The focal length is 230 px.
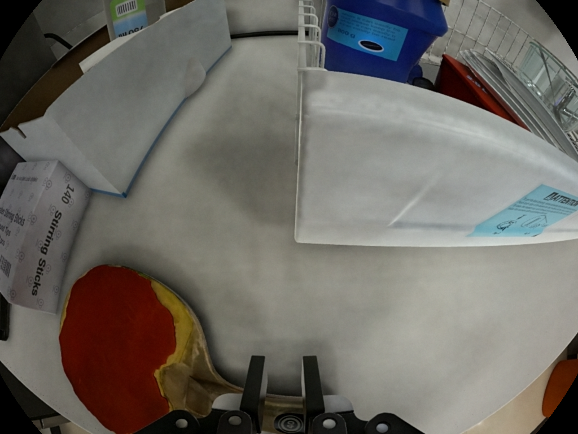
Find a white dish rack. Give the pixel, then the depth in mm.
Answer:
(411, 147), 52 mm

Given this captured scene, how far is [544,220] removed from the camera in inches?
3.26

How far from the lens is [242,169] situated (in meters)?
0.197

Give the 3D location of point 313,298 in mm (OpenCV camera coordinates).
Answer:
(17, 57, 151)

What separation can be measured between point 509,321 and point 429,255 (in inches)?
5.09

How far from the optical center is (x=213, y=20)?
0.717 ft

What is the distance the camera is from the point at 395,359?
13.0 centimetres

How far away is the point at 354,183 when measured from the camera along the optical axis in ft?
0.231

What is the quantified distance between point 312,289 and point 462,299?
5.31 inches

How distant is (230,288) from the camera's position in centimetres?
15.4

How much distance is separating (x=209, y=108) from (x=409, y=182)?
0.808 ft

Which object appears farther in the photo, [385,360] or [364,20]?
[364,20]

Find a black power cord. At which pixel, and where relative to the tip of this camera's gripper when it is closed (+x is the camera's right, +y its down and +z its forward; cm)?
[238,36], offset (-9.5, -42.9, 23.3)

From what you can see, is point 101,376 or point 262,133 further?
point 262,133

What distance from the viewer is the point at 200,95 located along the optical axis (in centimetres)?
25.0

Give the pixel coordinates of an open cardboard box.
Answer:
[102, 93]

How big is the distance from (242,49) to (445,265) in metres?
0.423

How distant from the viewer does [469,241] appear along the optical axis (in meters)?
0.118

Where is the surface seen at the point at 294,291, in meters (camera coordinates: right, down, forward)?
(0.004, 0.052, 0.154)
